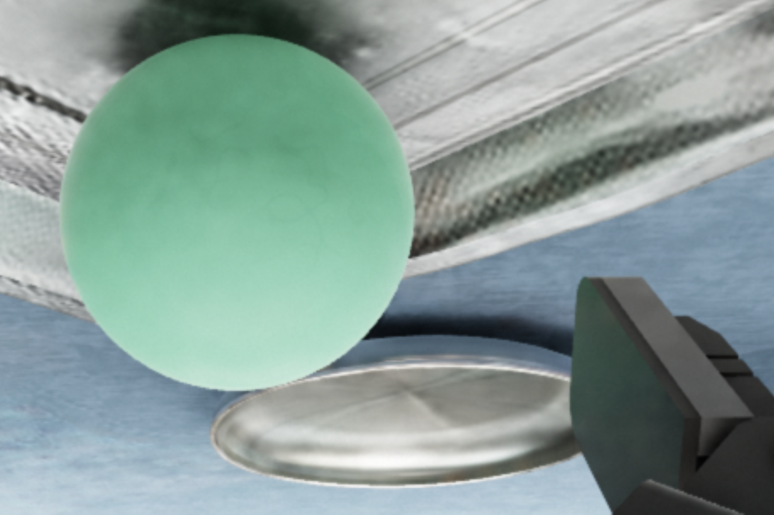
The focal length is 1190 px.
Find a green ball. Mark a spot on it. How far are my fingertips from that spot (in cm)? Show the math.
Where the fingertips would meet: pixel (235, 328), depth: about 15.5 cm
Green ball: pixel (279, 242), depth: about 18.5 cm
Forward = object depth - fingertip depth = 18.5 - 15.5 = 3.0 cm
Right of the fingertips: about 0.6 cm
Down from the fingertips: about -0.8 cm
Total distance = sqrt(forward^2 + right^2 + down^2) = sqrt(3.0^2 + 0.6^2 + (-0.8)^2) = 3.2 cm
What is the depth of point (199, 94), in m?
0.192
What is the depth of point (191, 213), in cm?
18.5
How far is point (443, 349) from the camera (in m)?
0.341
